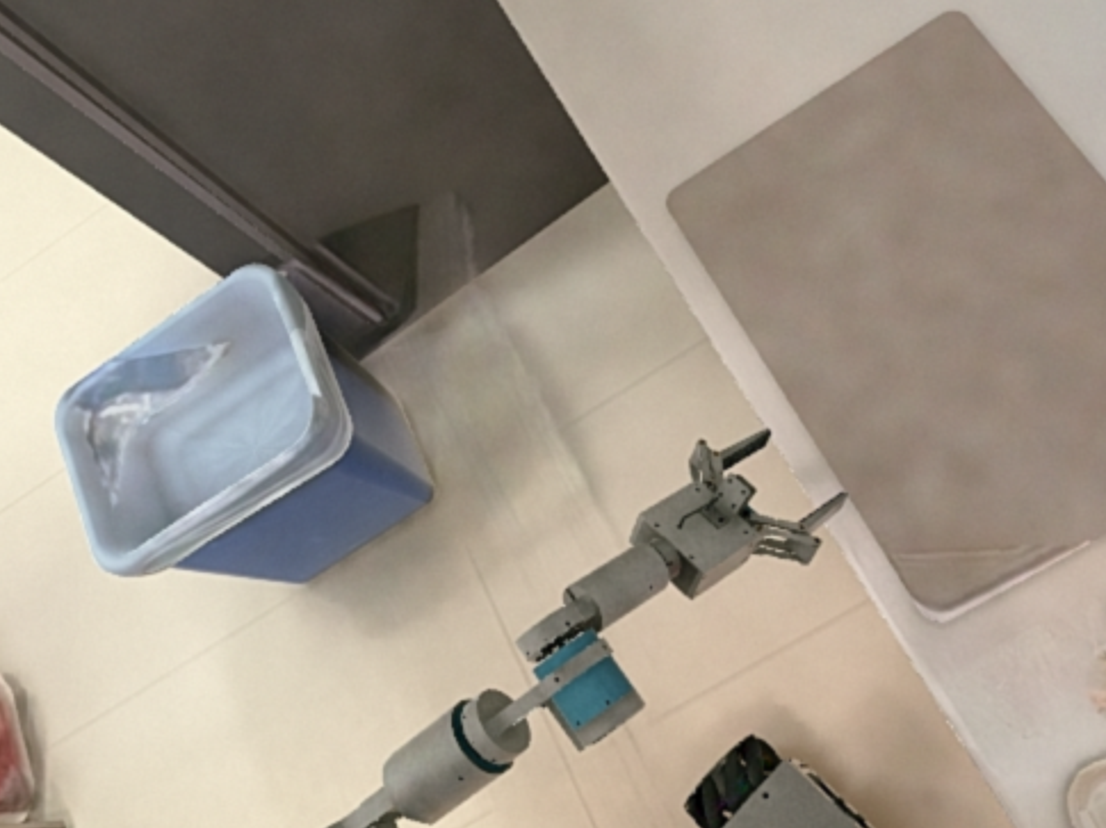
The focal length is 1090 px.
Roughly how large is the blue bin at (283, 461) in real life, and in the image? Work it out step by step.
Actual span ≈ 58.6 cm
Edges: (91, 551), (362, 366)
Span in pixels = sqrt((362 - 91)^2 + (551 - 366)^2) = 328 px
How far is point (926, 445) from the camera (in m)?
1.148
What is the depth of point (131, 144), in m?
1.625
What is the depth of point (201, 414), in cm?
206.7
